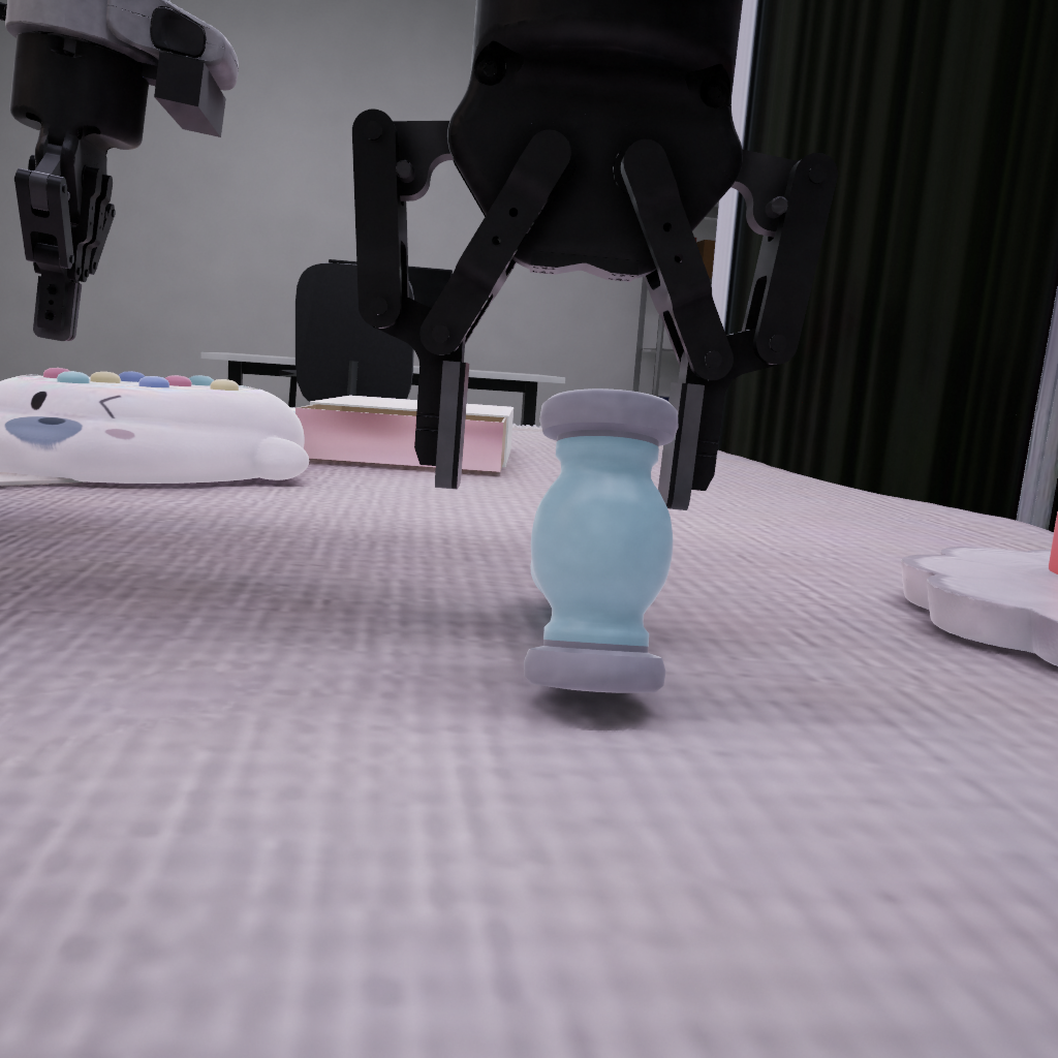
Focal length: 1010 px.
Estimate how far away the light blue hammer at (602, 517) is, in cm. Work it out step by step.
Actual span ~ 6.9 cm
Edge pixels: (593, 691), (610, 389)
Span in pixels = sqrt((610 - 593)**2 + (691 - 389)**2) = 302 px
Depth = focal length * actual span / span in pixels = 1010 * 6.9 / 302 = 23.1 cm
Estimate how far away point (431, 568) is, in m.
0.390
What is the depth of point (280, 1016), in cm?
12.2
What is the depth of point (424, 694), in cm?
24.3
